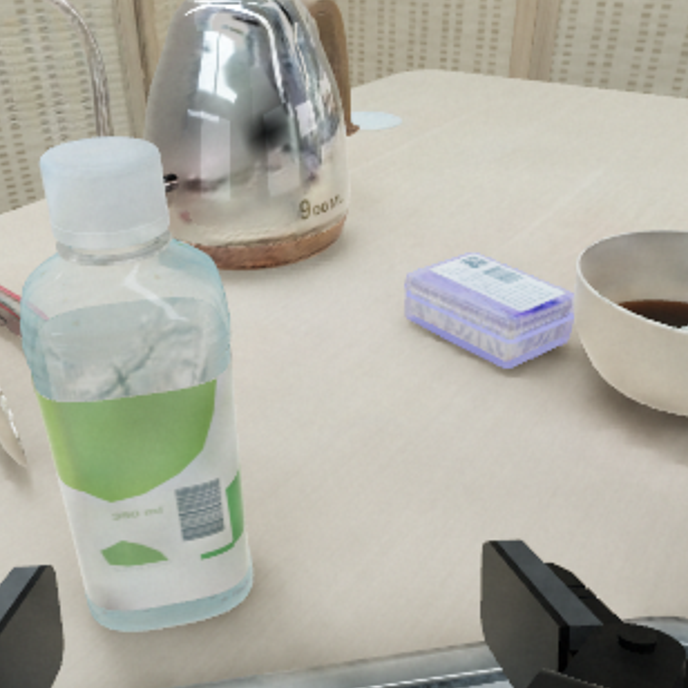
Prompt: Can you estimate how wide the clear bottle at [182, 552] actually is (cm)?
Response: roughly 5.4 centimeters

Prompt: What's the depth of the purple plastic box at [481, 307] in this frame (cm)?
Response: Close to 36.5 centimeters.

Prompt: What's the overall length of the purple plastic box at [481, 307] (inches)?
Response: I'd put the purple plastic box at [481, 307] at 3.6 inches.

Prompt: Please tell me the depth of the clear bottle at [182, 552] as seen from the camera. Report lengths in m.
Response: I'd estimate 0.224 meters.

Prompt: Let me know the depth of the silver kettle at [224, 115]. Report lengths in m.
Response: Around 0.422 meters.

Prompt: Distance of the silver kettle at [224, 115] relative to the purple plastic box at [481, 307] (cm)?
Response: 19.2 centimeters or so.

